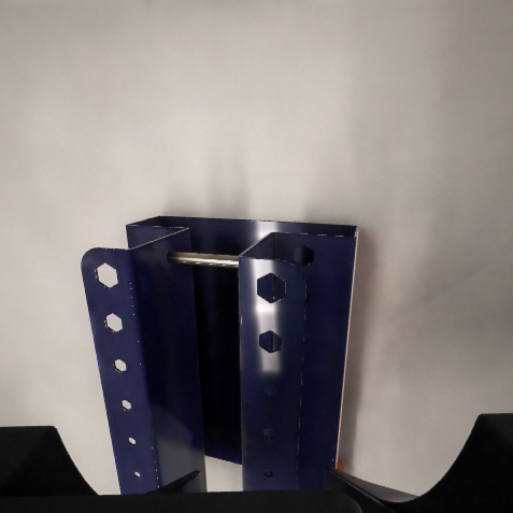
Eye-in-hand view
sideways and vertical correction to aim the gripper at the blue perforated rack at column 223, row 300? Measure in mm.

left: 23 millimeters; up: 39 millimeters

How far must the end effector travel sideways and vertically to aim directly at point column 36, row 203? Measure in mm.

left: 158 millimeters; up: 95 millimeters

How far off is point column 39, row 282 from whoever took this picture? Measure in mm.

around 266 millimeters

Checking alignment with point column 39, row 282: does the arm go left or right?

left

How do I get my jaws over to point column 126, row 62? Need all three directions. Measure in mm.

left: 74 millimeters; up: 176 millimeters; forward: 115 millimeters

